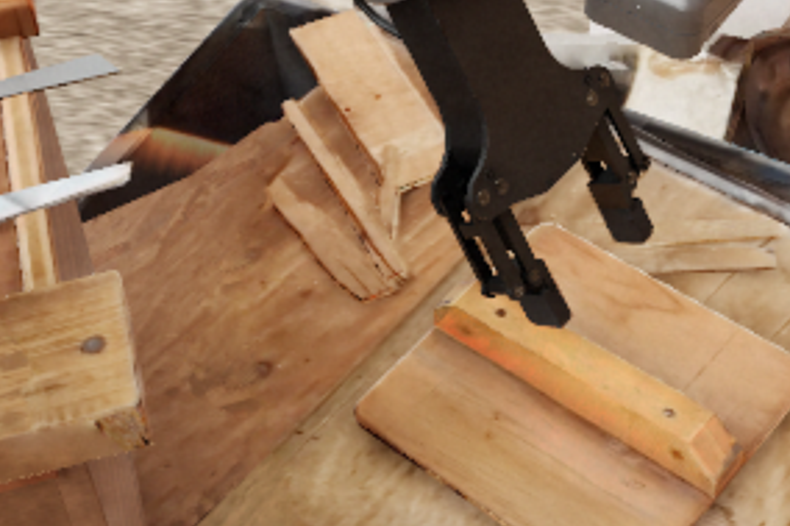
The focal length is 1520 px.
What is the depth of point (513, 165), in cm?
58.1
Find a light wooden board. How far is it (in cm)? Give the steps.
Pixel: (571, 421)
Edges: (442, 298), (722, 491)
Apparent size = √((722 − 442)² + (491 − 298)²) = 340 px
True size ≈ 14.8 cm
Depth = focal length × true size / apparent size = 1520 × 14.8 / 340 = 66.2 cm
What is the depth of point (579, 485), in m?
0.649
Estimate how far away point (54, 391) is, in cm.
43.8
